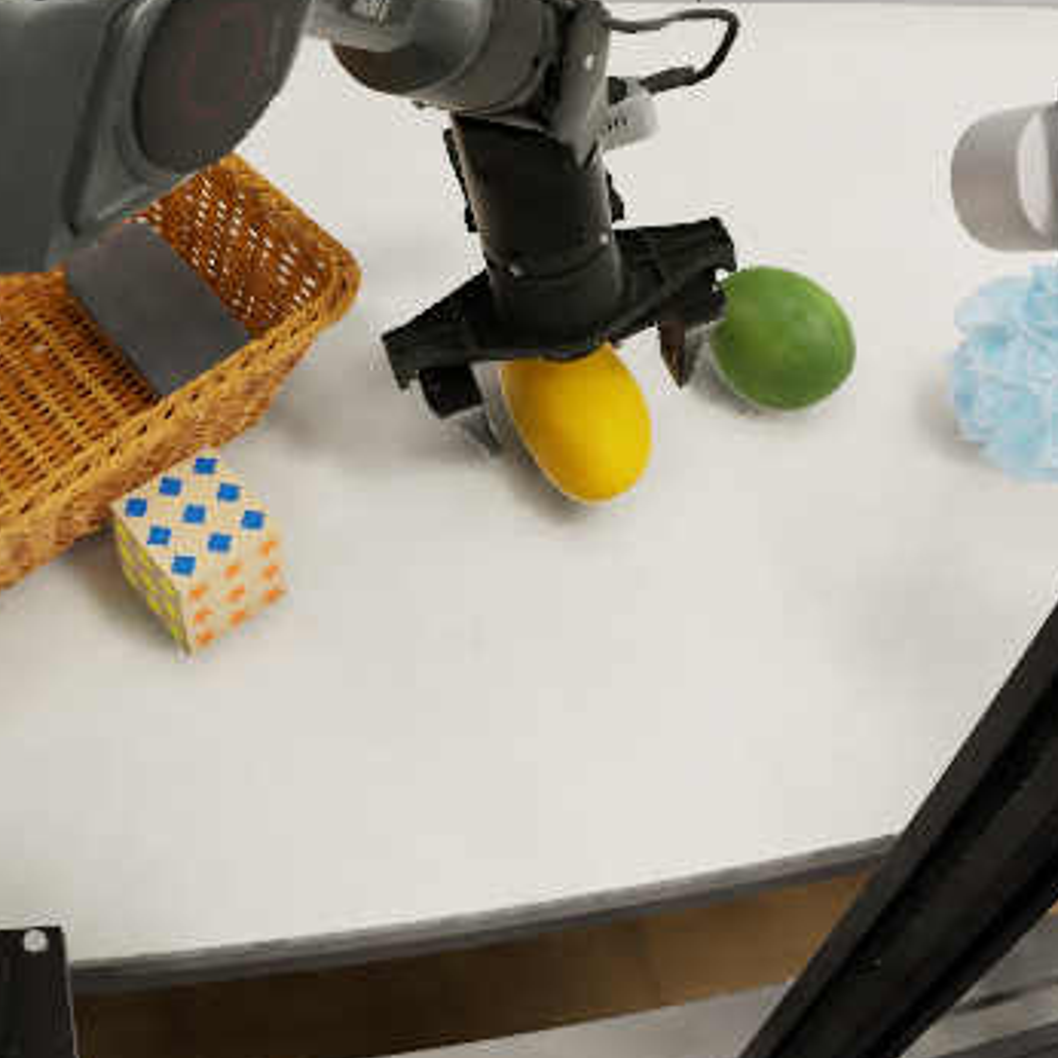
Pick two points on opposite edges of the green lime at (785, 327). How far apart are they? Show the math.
Actual size ≈ 7.2 cm
Opposite edges: (768, 409), (798, 272)
Size in pixels = √((798 - 768)² + (409 - 272)²) = 140 px
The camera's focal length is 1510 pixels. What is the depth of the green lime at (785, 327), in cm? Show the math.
Depth = focal length · actual size / size in pixels = 1510 · 7.2 / 140 = 77.7 cm
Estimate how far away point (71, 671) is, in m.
0.607
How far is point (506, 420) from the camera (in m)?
0.756
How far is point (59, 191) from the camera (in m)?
0.282
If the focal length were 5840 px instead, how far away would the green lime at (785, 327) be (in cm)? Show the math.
Depth = focal length · actual size / size in pixels = 5840 · 7.2 / 140 = 300.3 cm
